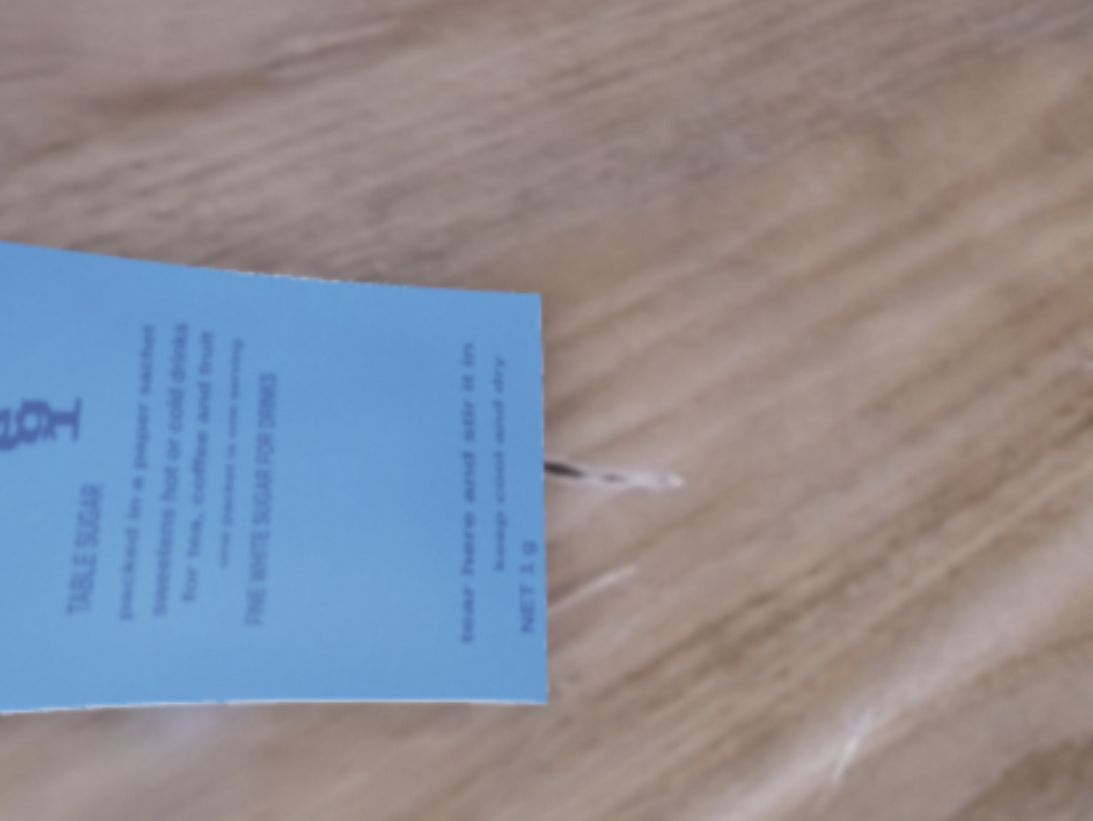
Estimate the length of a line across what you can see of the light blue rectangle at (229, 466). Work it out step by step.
Real span ~ 6.3 cm
Edge pixels: (229, 271), (229, 702)
Span in the image = 702 - 271 = 431 px
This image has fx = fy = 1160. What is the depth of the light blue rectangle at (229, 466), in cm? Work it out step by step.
Depth = focal length * real span / span in the image = 1160 * 6.3 / 431 = 17.0 cm
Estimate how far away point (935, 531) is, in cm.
19.8
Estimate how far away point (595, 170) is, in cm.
19.9
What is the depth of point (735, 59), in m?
0.22
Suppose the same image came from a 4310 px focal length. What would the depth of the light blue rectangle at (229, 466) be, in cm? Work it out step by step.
Depth = focal length * real span / span in the image = 4310 * 6.3 / 431 = 63.0 cm
